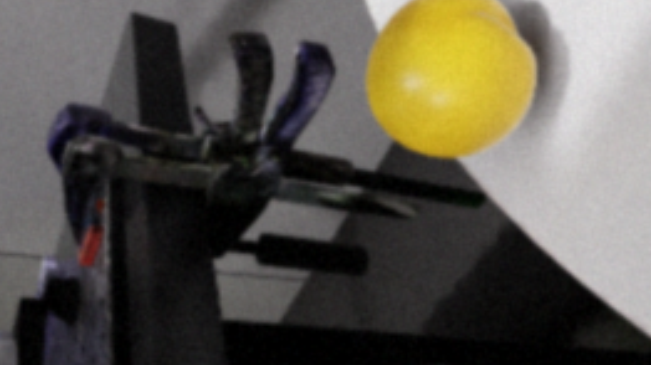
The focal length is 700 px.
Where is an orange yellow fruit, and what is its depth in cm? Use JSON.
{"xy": [470, 55], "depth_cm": 22.0}
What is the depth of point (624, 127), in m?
0.210
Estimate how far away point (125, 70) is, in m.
0.551
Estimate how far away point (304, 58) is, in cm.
42.0
